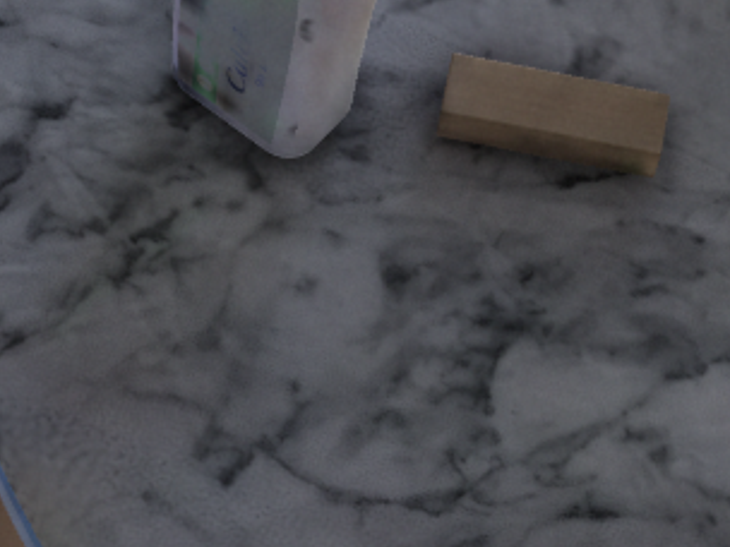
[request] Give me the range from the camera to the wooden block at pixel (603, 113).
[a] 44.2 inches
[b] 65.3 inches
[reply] [a] 44.2 inches
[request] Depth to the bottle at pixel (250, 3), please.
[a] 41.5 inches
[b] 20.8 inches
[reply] [a] 41.5 inches
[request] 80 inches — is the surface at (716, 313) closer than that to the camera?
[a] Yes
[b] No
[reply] [a] Yes
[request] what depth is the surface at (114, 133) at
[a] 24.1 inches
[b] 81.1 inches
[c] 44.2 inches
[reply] [c] 44.2 inches
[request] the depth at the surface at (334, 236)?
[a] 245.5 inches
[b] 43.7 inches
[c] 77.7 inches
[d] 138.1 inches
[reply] [b] 43.7 inches
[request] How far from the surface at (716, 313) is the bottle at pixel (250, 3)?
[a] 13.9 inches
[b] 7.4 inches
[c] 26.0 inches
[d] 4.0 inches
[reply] [b] 7.4 inches
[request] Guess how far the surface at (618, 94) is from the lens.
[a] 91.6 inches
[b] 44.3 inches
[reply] [b] 44.3 inches
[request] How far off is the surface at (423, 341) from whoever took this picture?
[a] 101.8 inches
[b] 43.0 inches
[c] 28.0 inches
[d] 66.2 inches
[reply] [b] 43.0 inches
